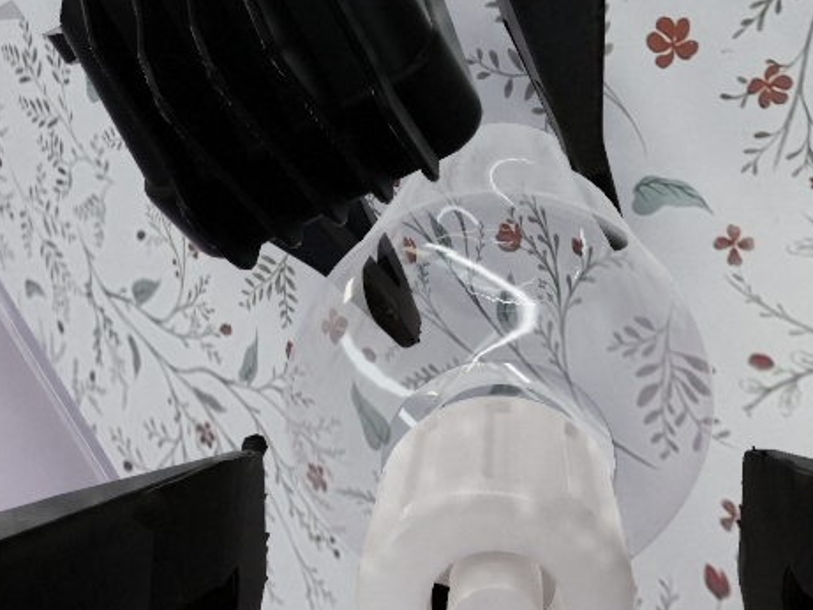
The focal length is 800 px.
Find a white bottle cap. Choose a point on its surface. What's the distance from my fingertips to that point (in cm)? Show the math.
Where the fingertips would meet: pixel (506, 516), depth: about 8.9 cm
White bottle cap: pixel (469, 582), depth: about 7.5 cm
Forward = object depth - fingertip depth = 7.5 - 8.9 = -1.4 cm
Right of the fingertips: about -0.3 cm
Down from the fingertips: about 0.2 cm
Total distance = sqrt(forward^2 + right^2 + down^2) = sqrt((-1.4)^2 + (-0.3)^2 + 0.2^2) = 1.4 cm
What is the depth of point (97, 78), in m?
0.082
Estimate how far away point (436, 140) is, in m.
0.084
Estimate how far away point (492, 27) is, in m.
0.298
